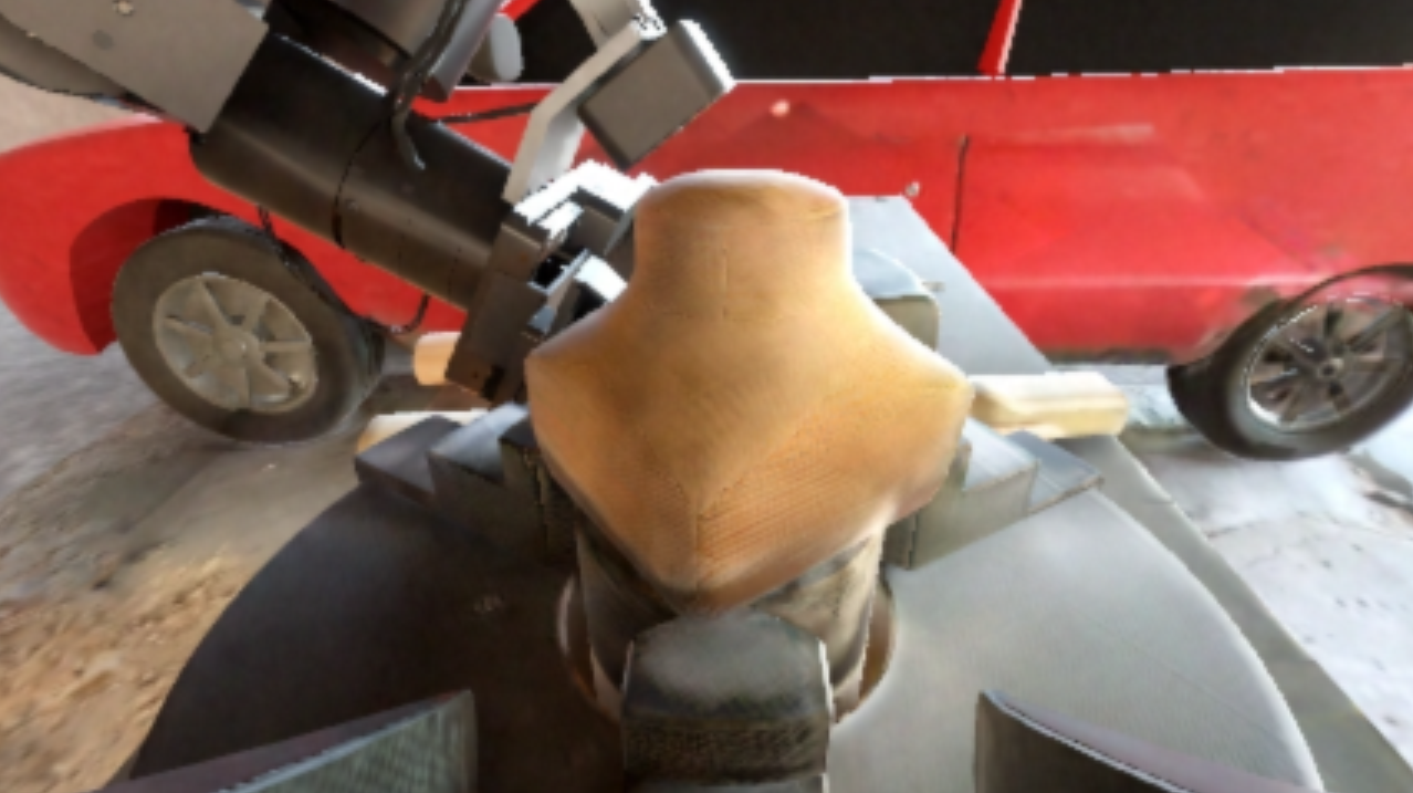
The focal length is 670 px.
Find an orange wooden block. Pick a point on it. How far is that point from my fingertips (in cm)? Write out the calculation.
Where the fingertips would meet: pixel (718, 747), depth ≈ 7.9 cm
Orange wooden block: pixel (751, 320), depth ≈ 8.3 cm
Forward = object depth − fingertip depth = 8.3 − 7.9 = 0.4 cm
Right of the fingertips ≈ 0.4 cm
Down from the fingertips ≈ -5.1 cm
Straight-line distance = √(forward² + right² + down²) = √(0.4² + 0.4² + (-5.1)²) = 5.1 cm
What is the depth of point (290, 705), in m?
0.10
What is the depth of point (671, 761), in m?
0.07
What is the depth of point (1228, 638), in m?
0.12
